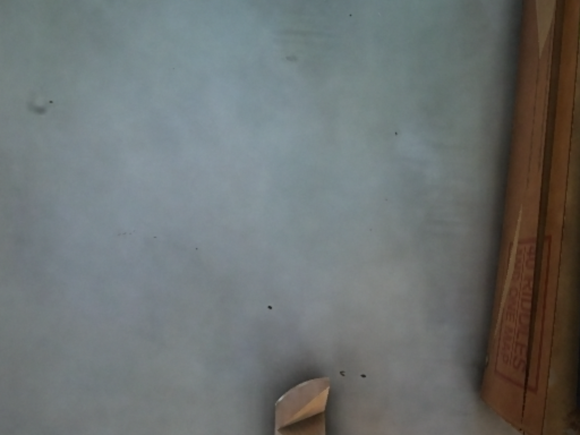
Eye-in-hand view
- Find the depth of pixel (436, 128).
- 20.5 cm
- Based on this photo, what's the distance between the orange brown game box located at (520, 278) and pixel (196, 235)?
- 14.3 cm
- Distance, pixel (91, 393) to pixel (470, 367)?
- 17.6 cm
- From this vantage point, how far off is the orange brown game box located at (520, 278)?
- 17.3 cm
